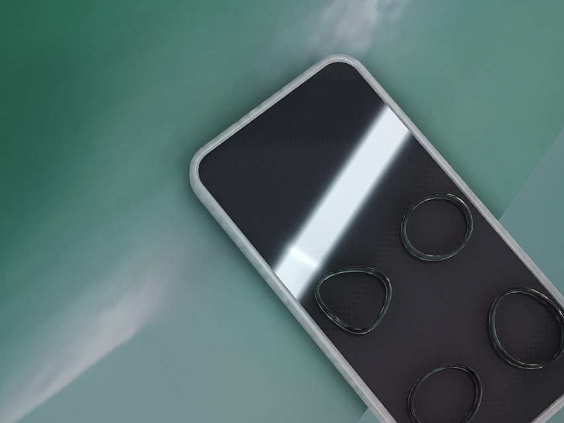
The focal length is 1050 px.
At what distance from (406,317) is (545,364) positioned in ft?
0.175

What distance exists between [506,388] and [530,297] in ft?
0.118

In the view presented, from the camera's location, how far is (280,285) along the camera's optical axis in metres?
0.389

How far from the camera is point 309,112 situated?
408mm

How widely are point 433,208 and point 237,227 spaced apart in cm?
7.5

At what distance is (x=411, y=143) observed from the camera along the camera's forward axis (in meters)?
0.407

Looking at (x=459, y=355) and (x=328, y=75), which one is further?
(x=328, y=75)

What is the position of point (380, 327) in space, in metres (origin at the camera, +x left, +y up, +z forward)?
(-0.036, -0.043, 0.388)

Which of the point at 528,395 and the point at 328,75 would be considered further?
the point at 328,75

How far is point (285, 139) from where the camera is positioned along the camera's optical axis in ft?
1.327

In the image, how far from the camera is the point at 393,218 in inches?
15.71

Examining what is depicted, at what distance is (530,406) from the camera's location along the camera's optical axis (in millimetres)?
384

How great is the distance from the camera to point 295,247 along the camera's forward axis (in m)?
0.394

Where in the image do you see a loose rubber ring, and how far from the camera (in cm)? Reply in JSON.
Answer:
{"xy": [380, 275], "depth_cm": 38.8}

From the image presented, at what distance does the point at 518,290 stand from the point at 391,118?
0.082 metres

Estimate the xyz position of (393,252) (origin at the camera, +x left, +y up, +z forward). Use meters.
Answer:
(-0.042, -0.015, 0.396)

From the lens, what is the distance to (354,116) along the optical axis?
0.409 metres
